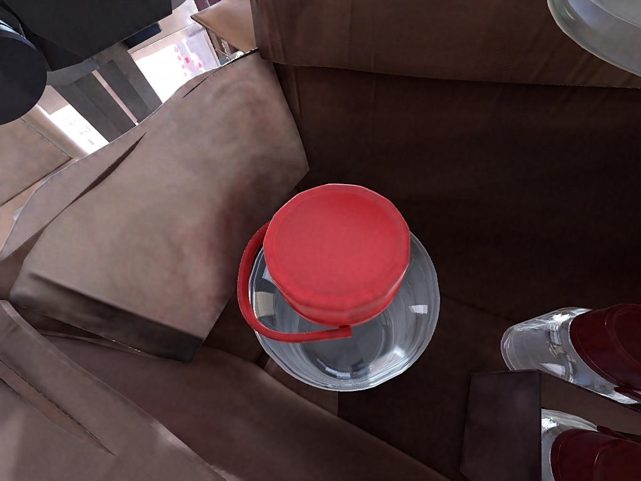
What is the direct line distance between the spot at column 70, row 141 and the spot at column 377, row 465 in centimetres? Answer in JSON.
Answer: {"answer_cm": 165.0}
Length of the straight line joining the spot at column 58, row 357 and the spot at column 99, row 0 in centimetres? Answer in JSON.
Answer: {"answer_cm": 48.6}
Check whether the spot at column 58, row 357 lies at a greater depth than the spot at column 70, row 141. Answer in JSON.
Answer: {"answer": false}
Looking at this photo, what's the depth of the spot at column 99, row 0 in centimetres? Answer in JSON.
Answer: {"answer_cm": 30.9}
